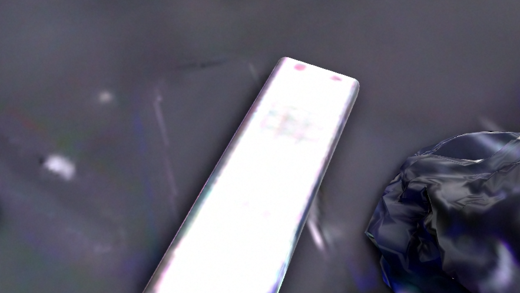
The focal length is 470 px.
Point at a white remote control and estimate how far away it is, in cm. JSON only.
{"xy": [235, 279], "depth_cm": 20.7}
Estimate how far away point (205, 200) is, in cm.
23.1
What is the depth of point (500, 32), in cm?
34.5
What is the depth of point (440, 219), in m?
0.233
